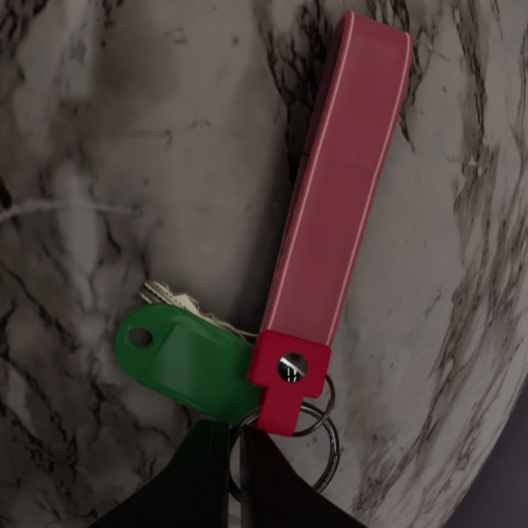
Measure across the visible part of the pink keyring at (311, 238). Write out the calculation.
Actual size: about 1.8 cm
Edge pixels: (283, 231), (358, 250)
Size in pixels = sqrt((358 - 283)^2 + (250 - 231)^2) = 77 px
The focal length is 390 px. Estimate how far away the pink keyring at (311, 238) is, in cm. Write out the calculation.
Depth = focal length * actual size / size in pixels = 390 * 1.8 / 77 = 9.1 cm
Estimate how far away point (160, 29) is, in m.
0.08
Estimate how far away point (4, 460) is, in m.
0.08
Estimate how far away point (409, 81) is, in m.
0.11
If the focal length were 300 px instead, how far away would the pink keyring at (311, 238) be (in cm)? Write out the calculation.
Depth = focal length * actual size / size in pixels = 300 * 1.8 / 77 = 7.0 cm
